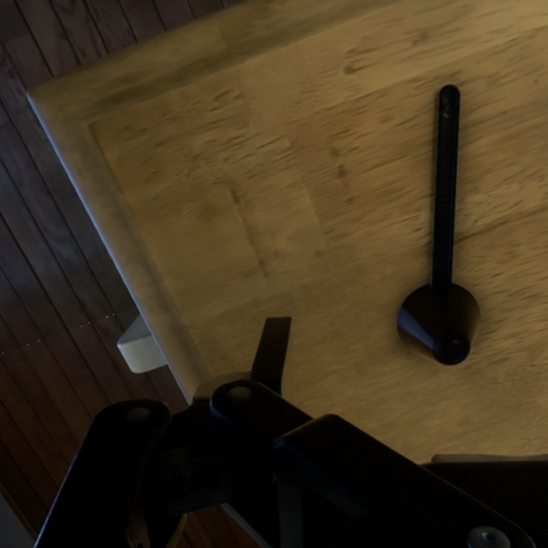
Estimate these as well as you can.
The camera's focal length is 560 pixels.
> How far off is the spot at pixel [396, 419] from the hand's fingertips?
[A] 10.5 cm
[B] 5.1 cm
A
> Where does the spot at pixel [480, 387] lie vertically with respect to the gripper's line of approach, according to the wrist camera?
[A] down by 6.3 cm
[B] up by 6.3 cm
A
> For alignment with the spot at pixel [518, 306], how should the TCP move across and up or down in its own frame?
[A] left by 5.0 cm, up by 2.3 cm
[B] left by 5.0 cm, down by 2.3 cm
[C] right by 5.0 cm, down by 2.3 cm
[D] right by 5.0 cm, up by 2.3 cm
C
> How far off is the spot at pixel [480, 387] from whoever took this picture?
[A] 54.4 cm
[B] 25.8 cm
B
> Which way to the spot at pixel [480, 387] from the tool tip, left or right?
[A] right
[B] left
A
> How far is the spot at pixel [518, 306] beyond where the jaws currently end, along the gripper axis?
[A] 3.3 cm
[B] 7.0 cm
B
